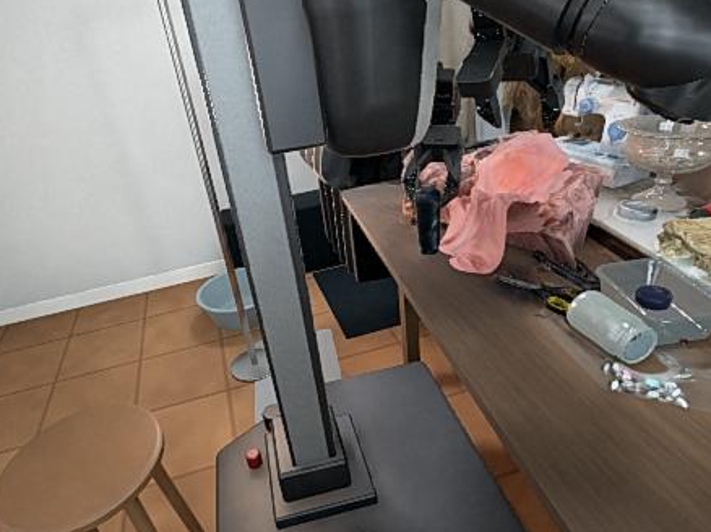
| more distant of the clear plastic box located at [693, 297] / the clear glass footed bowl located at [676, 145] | The clear glass footed bowl. |
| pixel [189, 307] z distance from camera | 240.1 cm. |
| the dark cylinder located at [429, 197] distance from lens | 92.0 cm. |
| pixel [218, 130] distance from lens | 69.1 cm. |
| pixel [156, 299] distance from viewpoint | 250.3 cm. |
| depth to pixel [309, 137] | 71.1 cm. |
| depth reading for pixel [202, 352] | 206.5 cm. |
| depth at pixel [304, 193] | 258.6 cm. |
